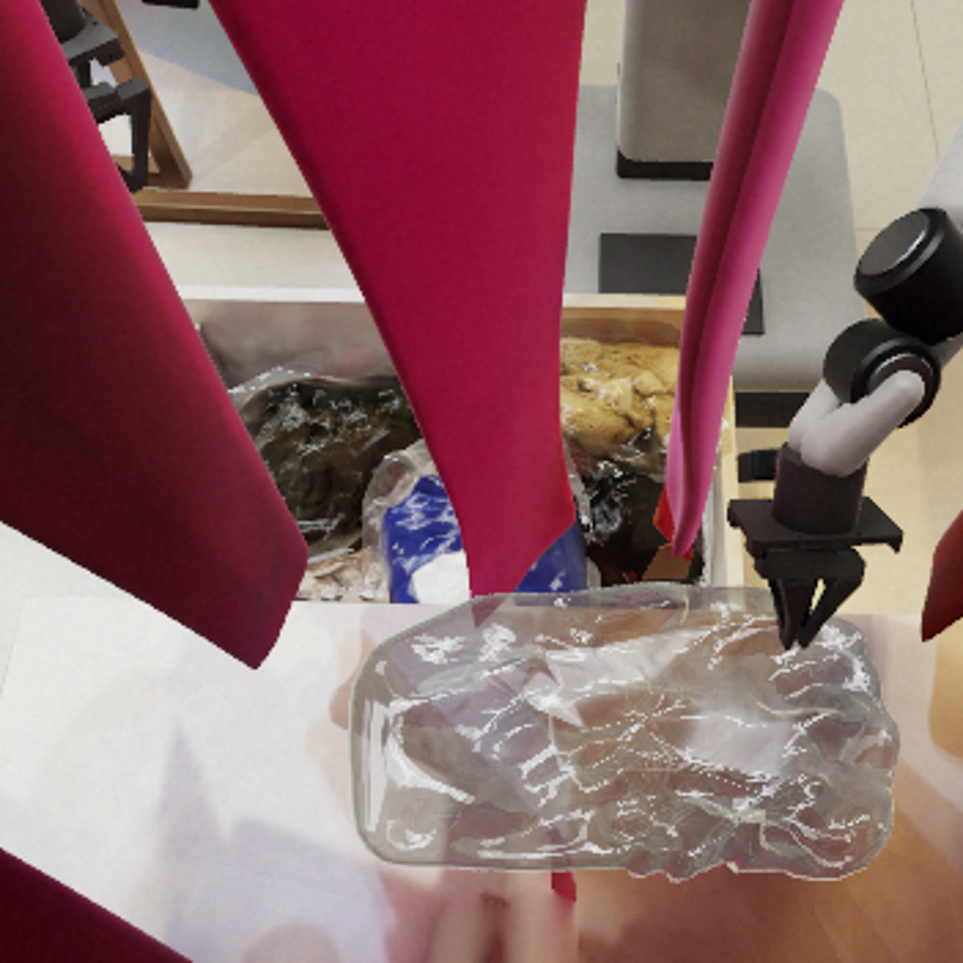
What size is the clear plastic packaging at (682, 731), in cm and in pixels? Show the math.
Actual size ≈ 37.2 cm
Edge pixels: (349, 731), (899, 731)
Size in the image = 899 - 349 = 550 px
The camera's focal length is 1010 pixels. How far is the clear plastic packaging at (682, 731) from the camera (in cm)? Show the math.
Distance = focal length * actual size / size in the image = 1010 * 37.2 / 550 = 68.3 cm
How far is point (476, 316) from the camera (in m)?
0.432
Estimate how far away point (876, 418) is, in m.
0.600
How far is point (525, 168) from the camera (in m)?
0.399
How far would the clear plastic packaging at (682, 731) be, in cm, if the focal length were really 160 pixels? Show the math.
Distance = focal length * actual size / size in the image = 160 * 37.2 / 550 = 10.8 cm
